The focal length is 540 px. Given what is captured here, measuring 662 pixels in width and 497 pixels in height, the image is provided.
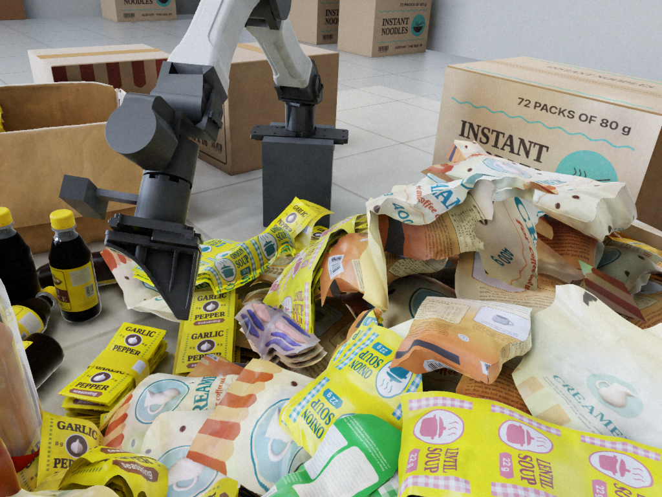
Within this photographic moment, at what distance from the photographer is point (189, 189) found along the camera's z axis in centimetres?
62.9

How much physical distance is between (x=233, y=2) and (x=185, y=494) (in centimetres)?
56.3

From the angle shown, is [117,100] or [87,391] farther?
[117,100]

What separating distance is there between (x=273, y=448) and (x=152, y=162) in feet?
1.035

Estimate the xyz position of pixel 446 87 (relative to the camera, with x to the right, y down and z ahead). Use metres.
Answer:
(0.259, -0.361, 1.212)

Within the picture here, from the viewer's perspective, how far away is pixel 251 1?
0.720m

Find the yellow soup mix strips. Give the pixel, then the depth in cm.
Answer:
(228,270), 76.2 cm

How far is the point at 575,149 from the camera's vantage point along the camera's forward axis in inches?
39.94

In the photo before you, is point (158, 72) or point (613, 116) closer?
point (613, 116)

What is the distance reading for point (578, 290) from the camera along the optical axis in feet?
1.635

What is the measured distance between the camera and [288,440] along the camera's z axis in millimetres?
460

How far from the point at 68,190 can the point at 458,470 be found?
46.7 cm

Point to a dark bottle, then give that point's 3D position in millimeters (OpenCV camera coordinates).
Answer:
(65,277), at (-387, 42, 788)

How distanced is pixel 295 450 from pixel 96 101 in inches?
43.59

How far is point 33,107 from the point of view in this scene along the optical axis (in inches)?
48.27

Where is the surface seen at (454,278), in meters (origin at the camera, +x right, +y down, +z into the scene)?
(0.158, 0.039, 0.694)

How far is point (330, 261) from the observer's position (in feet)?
1.999

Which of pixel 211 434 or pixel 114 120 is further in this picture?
pixel 114 120

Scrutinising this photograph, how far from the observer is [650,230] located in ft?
2.319
